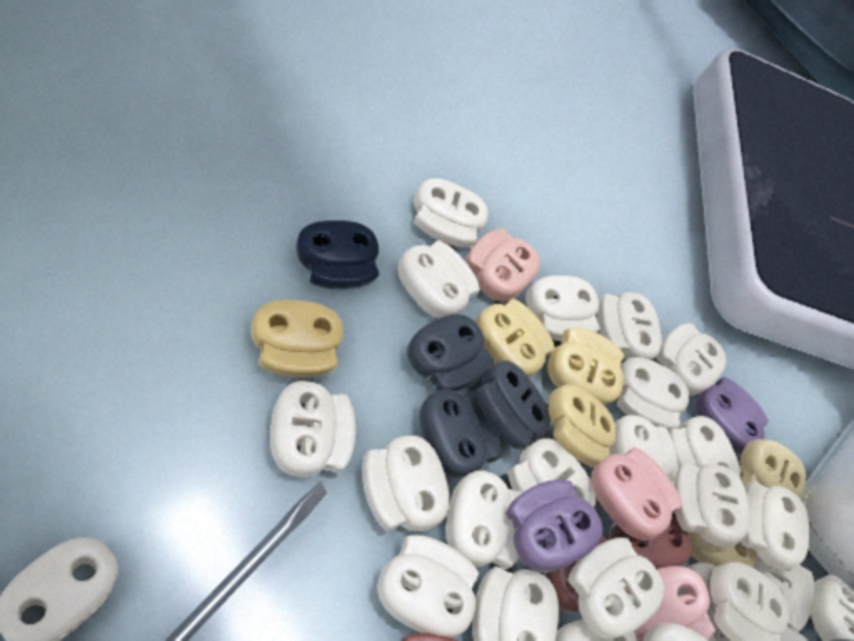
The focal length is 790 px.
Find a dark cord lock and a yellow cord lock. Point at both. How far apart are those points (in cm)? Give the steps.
Dark cord lock: at (469, 354), depth ≈ 18.1 cm
Yellow cord lock: at (289, 348), depth ≈ 16.5 cm
Offset across the image ≈ 3.9 cm
Depth offset = 18.1 - 16.5 = 1.6 cm
Straight-line distance = sqrt(offset across the image^2 + depth offset^2) = sqrt(3.9^2 + 1.6^2) = 4.2 cm
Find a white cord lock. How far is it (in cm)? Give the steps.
Pixel: (406, 468)
Edge pixels: (390, 442), (420, 530)
Apparent size = sqrt((420 - 390)^2 + (530 - 442)^2) = 93 px
True size ≈ 1.9 cm
Depth = focal length * true size / apparent size = 790 * 1.9 / 93 = 16.1 cm
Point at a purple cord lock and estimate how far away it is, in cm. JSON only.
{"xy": [724, 396], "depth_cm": 20.4}
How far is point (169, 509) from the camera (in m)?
0.147
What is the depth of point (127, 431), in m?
0.151
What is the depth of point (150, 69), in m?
0.194
